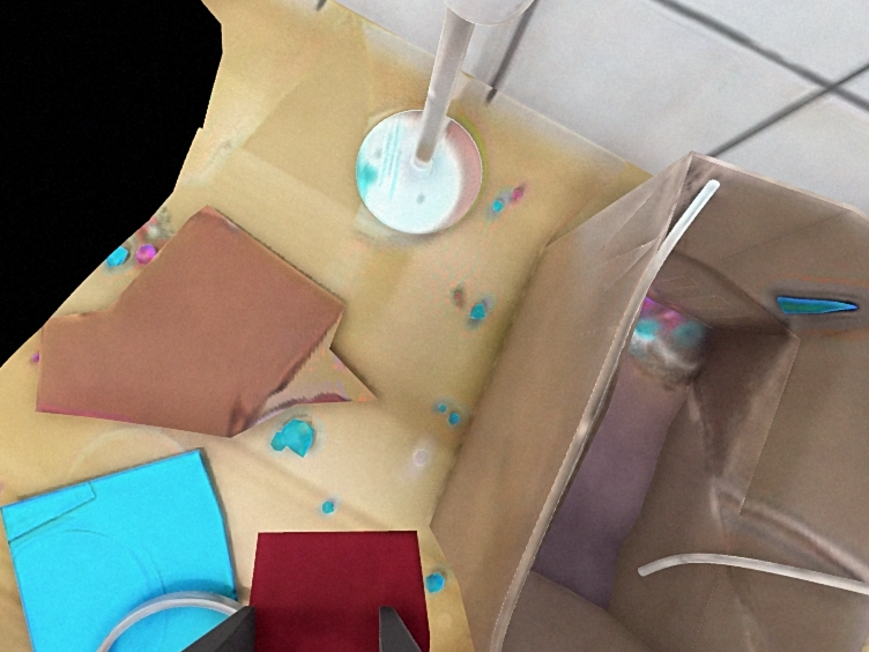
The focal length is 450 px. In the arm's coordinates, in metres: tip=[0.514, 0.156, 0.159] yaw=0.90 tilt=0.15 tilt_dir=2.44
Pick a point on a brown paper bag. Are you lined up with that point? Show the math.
Brown paper bag: at (734, 493)
Going straight down, the gripper lands at: (347, 486)
Offset right in the image ≈ 0.139 m
Offset up in the image ≈ 0.015 m
Image right, in the arm's axes = (cos(yaw), sin(yaw)) = (cos(0.90), sin(0.90)) = (0.622, 0.783)
Image up, in the arm's axes = (-sin(yaw), cos(yaw)) = (-0.783, 0.622)
Move = offset right × image right + offset up × image up = 0.139 × (0.622, 0.783) + 0.015 × (-0.783, 0.622) = (0.075, 0.118) m
Target = tip + move = (0.514, 0.156) + (0.075, 0.118) = (0.589, 0.274) m
Length of the move = √(0.075² + 0.118²) = 0.140 m
Lined up (within 0.02 m)? 0.140 ≥ 0.02, so no
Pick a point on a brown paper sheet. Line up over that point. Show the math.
Brown paper sheet: at (232, 299)
Going straight down, the gripper lands at: (347, 486)
Offset right in the image ≈ -0.055 m
Offset up in the image ≈ 0.089 m
Image right, in the arm's axes = (cos(yaw), sin(yaw)) = (cos(0.90), sin(0.90)) = (0.622, 0.783)
Image up, in the arm's axes = (-sin(yaw), cos(yaw)) = (-0.783, 0.622)
Move = offset right × image right + offset up × image up = -0.055 × (0.622, 0.783) + 0.089 × (-0.783, 0.622) = (-0.104, 0.012) m
Target = tip + move = (0.514, 0.156) + (-0.104, 0.012) = (0.410, 0.168) m
Length of the move = √((-0.104)² + 0.012²) = 0.105 m
Lined up before moving (within 0.02 m)? 0.105 ≥ 0.02, so no
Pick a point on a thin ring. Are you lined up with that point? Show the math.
Thin ring: at (212, 600)
Going straight down, the gripper lands at: (347, 486)
Offset right in the image ≈ -0.059 m
Offset up in the image ≈ -0.045 m
Image right, in the arm's axes = (cos(yaw), sin(yaw)) = (cos(0.90), sin(0.90)) = (0.622, 0.783)
Image up, in the arm's axes = (-sin(yaw), cos(yaw)) = (-0.783, 0.622)
Move = offset right × image right + offset up × image up = -0.059 × (0.622, 0.783) + (-0.045) × (-0.783, 0.622) = (-0.001, -0.074) m
Target = tip + move = (0.514, 0.156) + (-0.001, -0.074) = (0.513, 0.082) m
Length of the move = √((-0.001)² + (-0.074)²) = 0.074 m
Lined up (within 0.02 m)? 0.074 ≥ 0.02, so no
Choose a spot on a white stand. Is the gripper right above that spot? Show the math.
White stand: at (402, 183)
Going straight down, the gripper lands at: (347, 486)
Offset right in the image ≈ 0.027 m
Offset up in the image ≈ 0.146 m
Image right, in the arm's axes = (cos(yaw), sin(yaw)) = (cos(0.90), sin(0.90)) = (0.622, 0.783)
Image up, in the arm's axes = (-sin(yaw), cos(yaw)) = (-0.783, 0.622)
Move = offset right × image right + offset up × image up = 0.027 × (0.622, 0.783) + 0.146 × (-0.783, 0.622) = (-0.098, 0.112) m
Target = tip + move = (0.514, 0.156) + (-0.098, 0.112) = (0.416, 0.268) m
Length of the move = √((-0.098)² + 0.112²) = 0.149 m
Lined up (within 0.02 m)? 0.149 ≥ 0.02, so no
